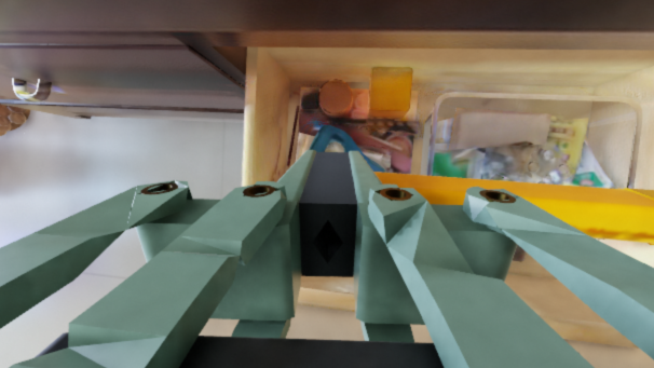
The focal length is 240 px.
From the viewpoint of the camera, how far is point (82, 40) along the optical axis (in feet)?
0.70

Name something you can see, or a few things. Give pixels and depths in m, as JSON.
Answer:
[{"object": "clear packaging", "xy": [550, 174], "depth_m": 0.301}, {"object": "small orange box", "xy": [382, 97], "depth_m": 0.309}]

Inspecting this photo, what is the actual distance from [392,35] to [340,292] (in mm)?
257

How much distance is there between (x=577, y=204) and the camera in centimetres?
8.1

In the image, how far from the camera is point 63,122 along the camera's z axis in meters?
0.69

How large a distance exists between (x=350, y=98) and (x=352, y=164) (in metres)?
0.28

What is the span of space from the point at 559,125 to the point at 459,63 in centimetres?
15.4

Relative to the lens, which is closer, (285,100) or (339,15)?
(339,15)

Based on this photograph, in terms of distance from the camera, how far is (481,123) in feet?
0.97

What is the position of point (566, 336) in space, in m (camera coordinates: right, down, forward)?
(0.252, 0.160, 0.244)

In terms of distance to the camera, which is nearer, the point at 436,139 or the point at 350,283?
the point at 350,283

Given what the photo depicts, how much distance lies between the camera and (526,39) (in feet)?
0.53

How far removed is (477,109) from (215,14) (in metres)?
0.30

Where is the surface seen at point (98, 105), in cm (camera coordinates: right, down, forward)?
(-43.3, -15.0, 46.2)

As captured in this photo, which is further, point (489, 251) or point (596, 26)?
point (596, 26)

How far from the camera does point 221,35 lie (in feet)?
0.61

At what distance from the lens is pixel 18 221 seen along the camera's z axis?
0.72 metres

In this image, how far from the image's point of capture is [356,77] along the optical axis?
35.0 centimetres
